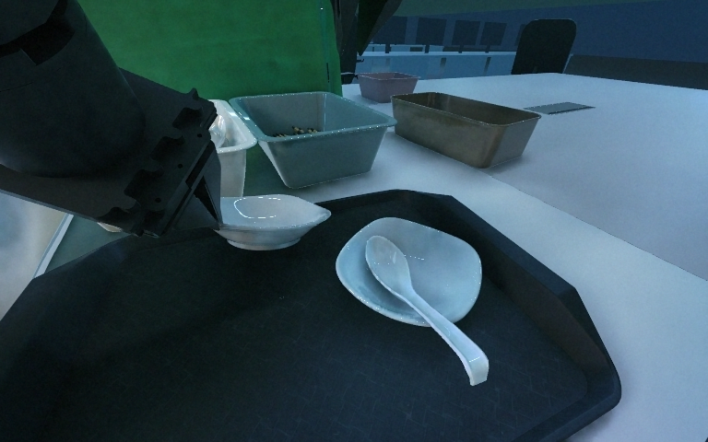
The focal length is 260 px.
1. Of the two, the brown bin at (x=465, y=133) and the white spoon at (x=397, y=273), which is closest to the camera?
the white spoon
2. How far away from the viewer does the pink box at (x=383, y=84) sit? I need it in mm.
~929 millimeters
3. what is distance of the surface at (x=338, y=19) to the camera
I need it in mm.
~300 millimeters
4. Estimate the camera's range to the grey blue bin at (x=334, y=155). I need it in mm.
~412 millimeters
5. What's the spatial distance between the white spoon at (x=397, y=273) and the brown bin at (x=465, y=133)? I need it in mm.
~368 millimeters
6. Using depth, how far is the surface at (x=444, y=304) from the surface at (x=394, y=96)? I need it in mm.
~567 millimeters
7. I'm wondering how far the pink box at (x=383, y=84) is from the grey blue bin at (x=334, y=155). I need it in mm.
~659 millimeters
